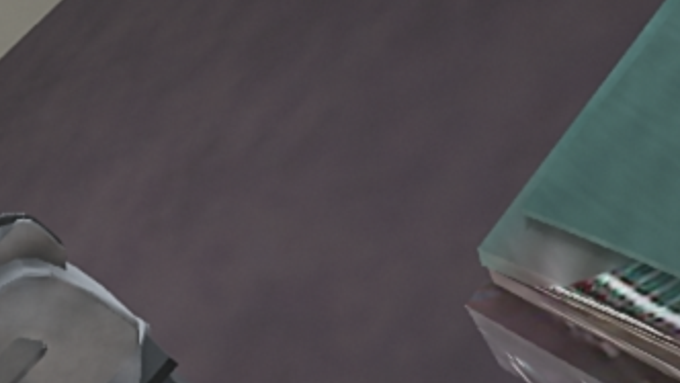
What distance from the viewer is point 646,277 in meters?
0.454

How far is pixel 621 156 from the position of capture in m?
0.492

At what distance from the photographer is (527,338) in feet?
1.681

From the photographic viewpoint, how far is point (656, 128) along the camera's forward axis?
49.5 cm

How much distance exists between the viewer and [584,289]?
0.464 meters

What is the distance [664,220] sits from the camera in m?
0.456
